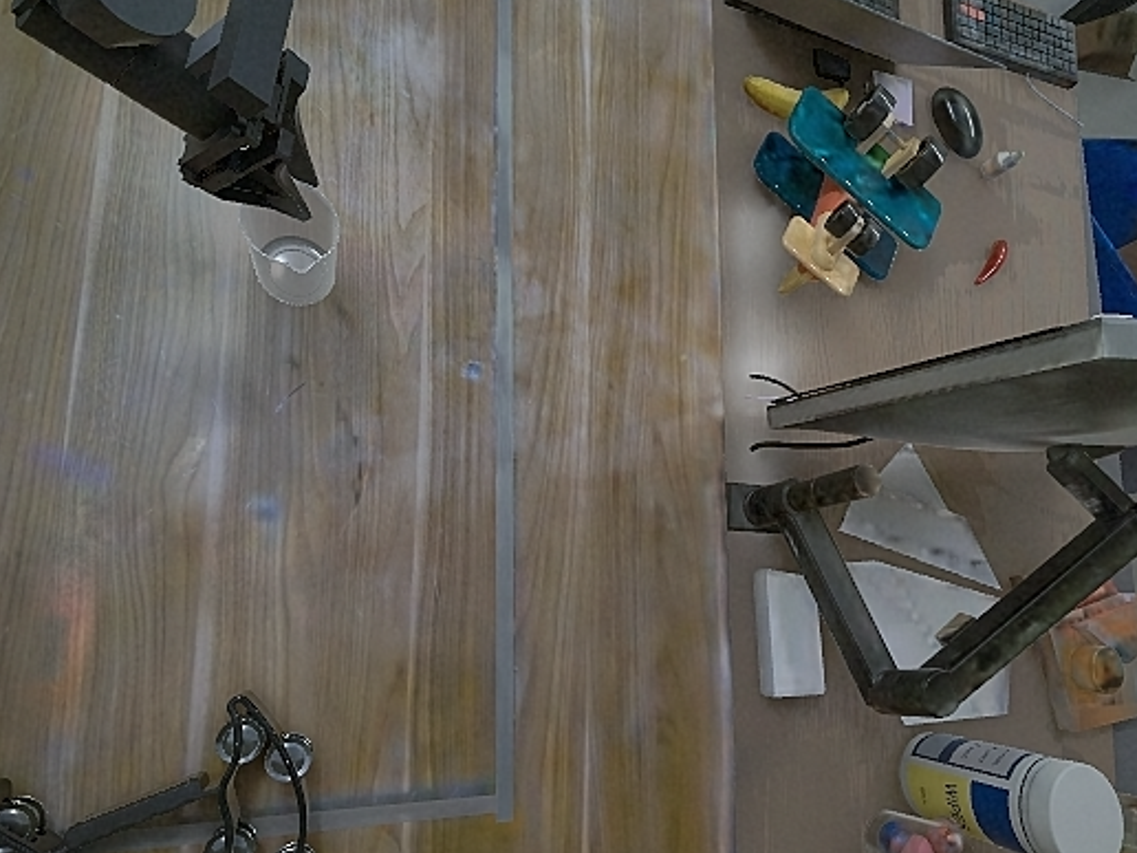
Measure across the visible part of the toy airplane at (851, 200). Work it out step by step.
Real size: about 21.9 cm
Edge pixels: (849, 115), (854, 286)
Size in the image = sqrt((854 - 849)^2 + (286 - 115)^2) = 171 px
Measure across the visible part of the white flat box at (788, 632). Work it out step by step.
Real size: about 14.4 cm
Edge pixels: (784, 573), (793, 696)
Size in the image = sqrt((793 - 784)^2 + (696 - 573)^2) = 123 px
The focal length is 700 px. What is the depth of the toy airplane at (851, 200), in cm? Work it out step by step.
Distance from the camera = focal length * real size / size in the image = 700 * 21.9 / 171 = 89.6 cm
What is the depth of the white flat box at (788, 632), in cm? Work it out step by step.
Distance from the camera = focal length * real size / size in the image = 700 * 14.4 / 123 = 82.0 cm
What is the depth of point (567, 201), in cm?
79.4
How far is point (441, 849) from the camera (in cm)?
65.2
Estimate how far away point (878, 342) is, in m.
0.995
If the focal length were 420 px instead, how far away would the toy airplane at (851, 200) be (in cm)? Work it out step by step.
Distance from the camera = focal length * real size / size in the image = 420 * 21.9 / 171 = 53.8 cm
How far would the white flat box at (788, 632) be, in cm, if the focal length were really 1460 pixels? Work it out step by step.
Distance from the camera = focal length * real size / size in the image = 1460 * 14.4 / 123 = 170.9 cm
